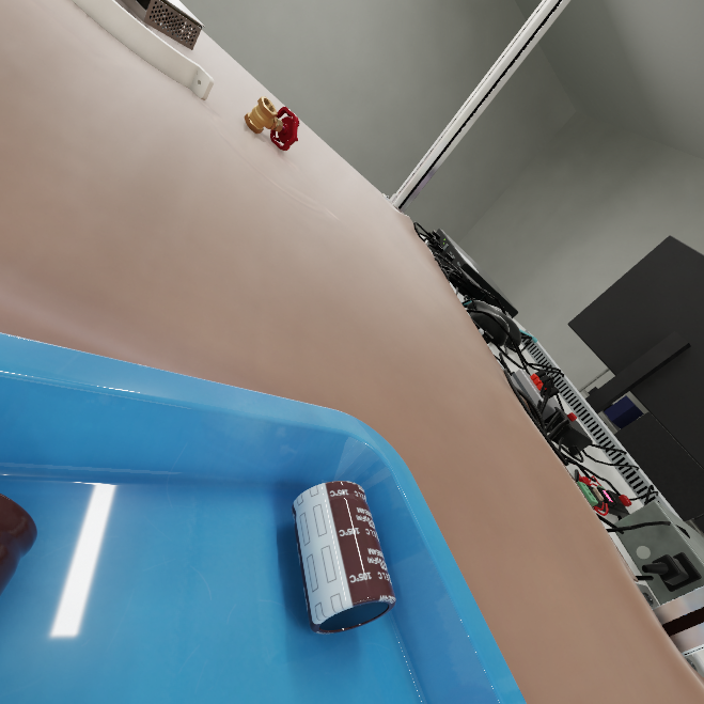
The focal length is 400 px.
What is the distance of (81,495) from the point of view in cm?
12.1

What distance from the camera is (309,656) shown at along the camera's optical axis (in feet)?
0.385

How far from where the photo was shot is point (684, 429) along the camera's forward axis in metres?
0.826

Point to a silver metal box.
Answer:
[170,19]

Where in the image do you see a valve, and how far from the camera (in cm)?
(259, 115), 63.5 cm

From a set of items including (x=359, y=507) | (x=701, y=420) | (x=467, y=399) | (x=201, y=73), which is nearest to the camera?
(x=359, y=507)

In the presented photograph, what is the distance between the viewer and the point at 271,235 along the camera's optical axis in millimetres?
395

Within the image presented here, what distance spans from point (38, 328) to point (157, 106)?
0.358 m

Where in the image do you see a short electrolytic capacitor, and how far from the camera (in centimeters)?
(349, 601), 11.2 centimeters

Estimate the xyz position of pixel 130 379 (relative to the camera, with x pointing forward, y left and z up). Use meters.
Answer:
(0.128, 0.063, -0.011)

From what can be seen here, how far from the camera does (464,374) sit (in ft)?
1.600

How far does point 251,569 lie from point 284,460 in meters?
0.045

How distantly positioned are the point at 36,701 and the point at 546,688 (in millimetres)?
214

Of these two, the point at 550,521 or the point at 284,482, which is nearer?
the point at 284,482

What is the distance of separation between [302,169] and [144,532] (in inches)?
26.54

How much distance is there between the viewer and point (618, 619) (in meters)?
0.267

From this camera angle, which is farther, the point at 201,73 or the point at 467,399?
the point at 201,73

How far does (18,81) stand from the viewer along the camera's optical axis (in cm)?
30.0

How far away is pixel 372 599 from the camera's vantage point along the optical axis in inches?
4.48

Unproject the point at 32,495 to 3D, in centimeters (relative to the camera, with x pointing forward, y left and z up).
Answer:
(11.4, 8.4, -4.0)
